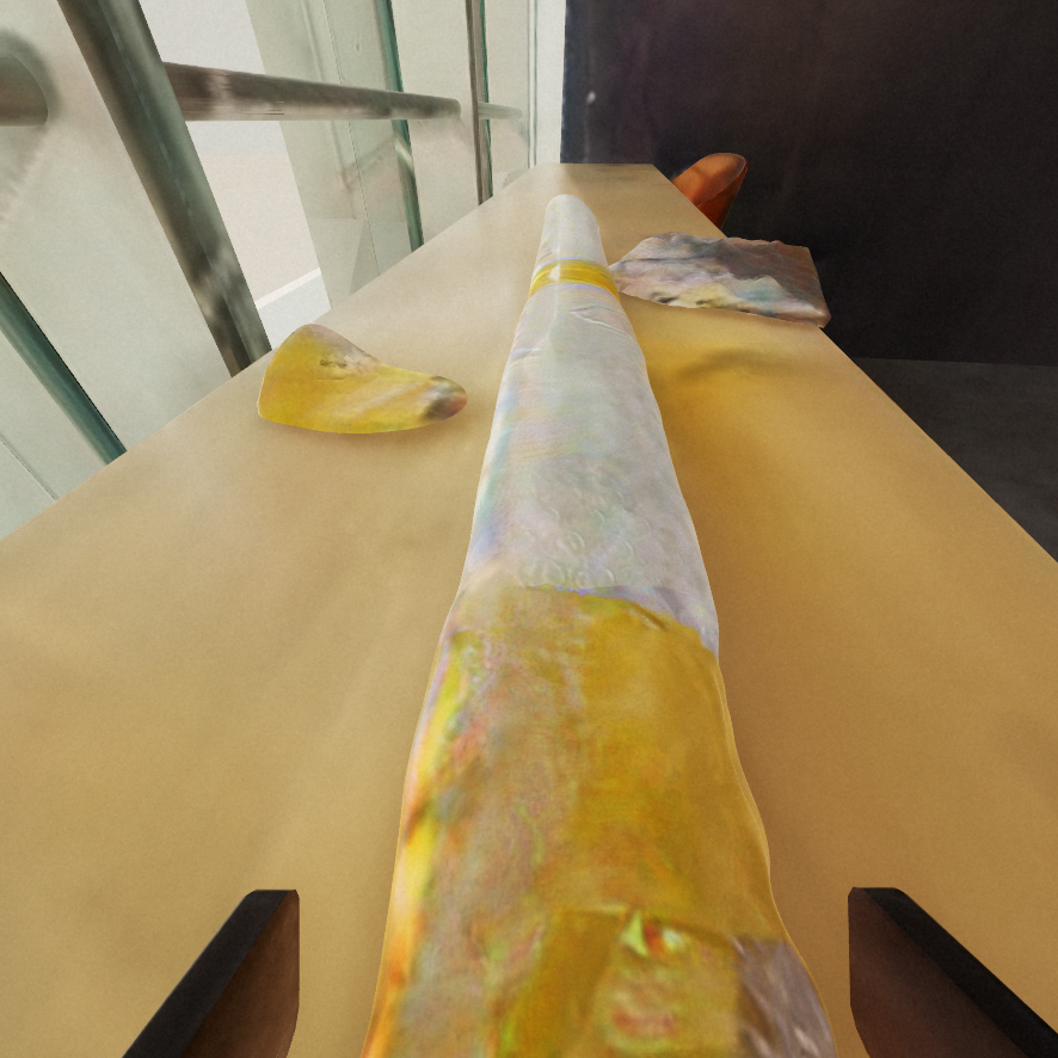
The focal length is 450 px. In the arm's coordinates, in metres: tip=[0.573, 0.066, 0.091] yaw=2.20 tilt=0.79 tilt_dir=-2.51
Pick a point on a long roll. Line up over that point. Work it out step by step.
Long roll: at (591, 641)
Spot straight below the gripper: (558, 926)
Gap right in the image: about 0.006 m
Gap up in the image: about 0.037 m
Image right, in the arm's axes = (cos(yaw), sin(yaw)) = (cos(2.20), sin(2.20)) = (-0.589, 0.808)
Image up, in the arm's axes = (-sin(yaw), cos(yaw)) = (-0.808, -0.589)
Move = gap right * image right + gap up * image up = 0.006 * (-0.589, 0.808) + 0.037 * (-0.808, -0.589) = (-0.033, -0.017) m
New position = tip + move = (0.573, 0.066) + (-0.033, -0.017) = (0.540, 0.049) m
Length of the move = sqrt((-0.033)^2 + (-0.017)^2) = 0.037 m
Already lined up (within 0.02 m)? 0.037 >= 0.02, so no
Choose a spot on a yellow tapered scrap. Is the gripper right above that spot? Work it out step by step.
Yellow tapered scrap: at (394, 399)
Spot straight below the gripper: (558, 926)
Gap right in the image: about -0.083 m
Gap up in the image: about 0.227 m
Image right, in the arm's axes = (cos(yaw), sin(yaw)) = (cos(2.20), sin(2.20)) = (-0.589, 0.808)
Image up, in the arm's axes = (-sin(yaw), cos(yaw)) = (-0.808, -0.589)
Move = gap right * image right + gap up * image up = -0.083 * (-0.589, 0.808) + 0.227 * (-0.808, -0.589) = (-0.135, -0.201) m
New position = tip + move = (0.573, 0.066) + (-0.135, -0.201) = (0.438, -0.135) m
Length of the move = sqrt((-0.135)^2 + (-0.201)^2) = 0.242 m
Lined up (within 0.02 m)? 0.242 >= 0.02, so no
